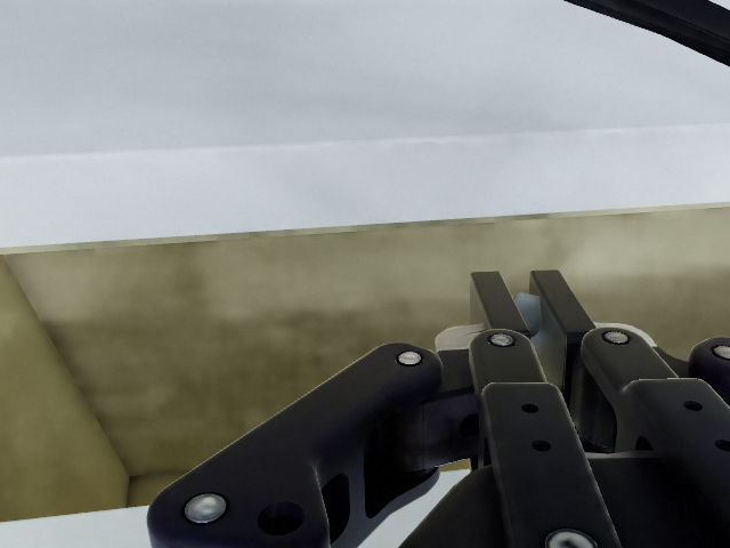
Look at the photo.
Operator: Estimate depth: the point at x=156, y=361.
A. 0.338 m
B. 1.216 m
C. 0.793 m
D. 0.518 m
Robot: A
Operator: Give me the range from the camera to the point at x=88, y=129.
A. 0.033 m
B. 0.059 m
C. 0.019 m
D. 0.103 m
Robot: D
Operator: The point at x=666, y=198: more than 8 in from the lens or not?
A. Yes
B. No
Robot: B
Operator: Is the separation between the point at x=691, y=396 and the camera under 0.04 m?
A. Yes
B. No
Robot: B
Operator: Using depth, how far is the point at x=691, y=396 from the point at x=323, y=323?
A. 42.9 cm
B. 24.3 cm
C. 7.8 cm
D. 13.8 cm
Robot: B
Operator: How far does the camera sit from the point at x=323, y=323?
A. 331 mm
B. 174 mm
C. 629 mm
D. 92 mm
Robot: A
